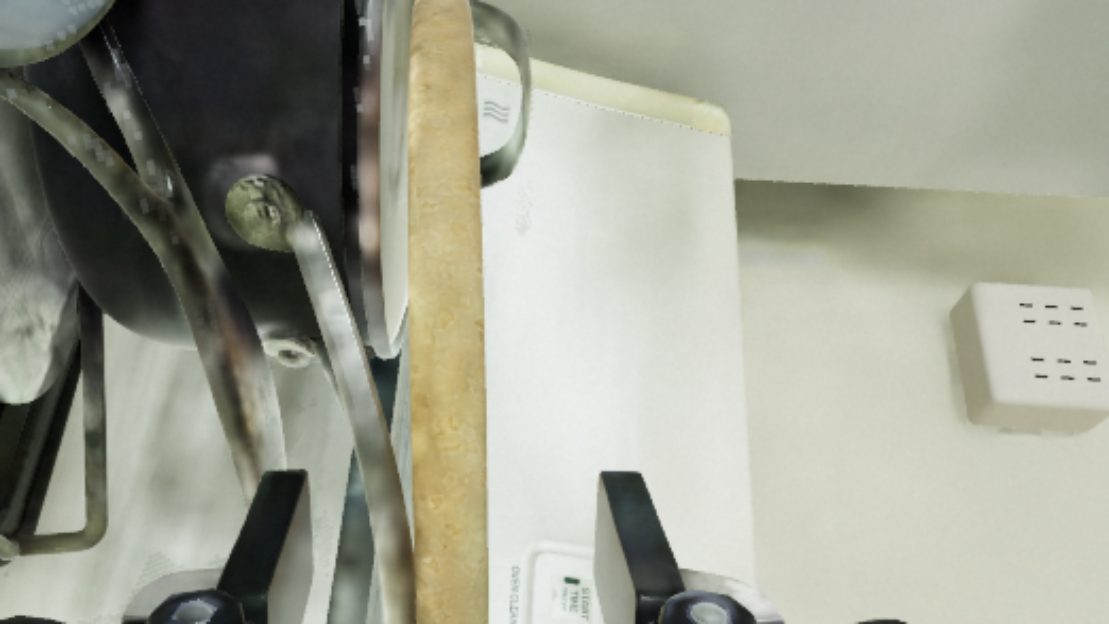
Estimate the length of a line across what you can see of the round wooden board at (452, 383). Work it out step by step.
Physical span ≈ 1.2 cm
Edge pixels: (410, 384), (486, 383)
Apparent span = sqrt((486 - 410)^2 + (384 - 383)^2) = 76 px
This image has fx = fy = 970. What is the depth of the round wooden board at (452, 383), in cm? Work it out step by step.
Distance from the camera = focal length * physical span / apparent span = 970 * 1.2 / 76 = 15.3 cm
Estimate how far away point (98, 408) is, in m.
0.317
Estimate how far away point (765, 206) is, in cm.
74.1
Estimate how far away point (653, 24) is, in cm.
51.1
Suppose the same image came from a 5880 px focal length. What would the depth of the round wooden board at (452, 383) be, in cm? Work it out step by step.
Distance from the camera = focal length * physical span / apparent span = 5880 * 1.2 / 76 = 92.8 cm
